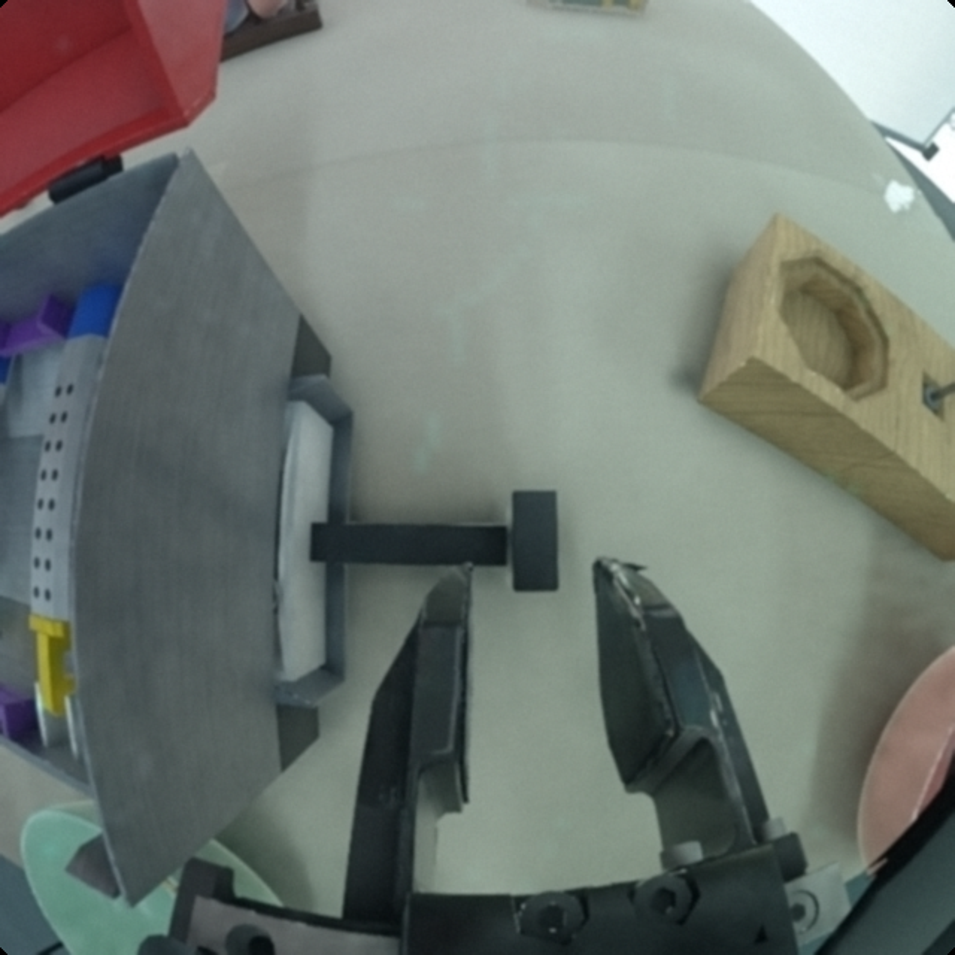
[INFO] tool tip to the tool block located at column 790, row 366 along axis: 3.7 centimetres
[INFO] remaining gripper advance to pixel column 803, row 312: 7.4 centimetres
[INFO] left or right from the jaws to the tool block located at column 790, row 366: right
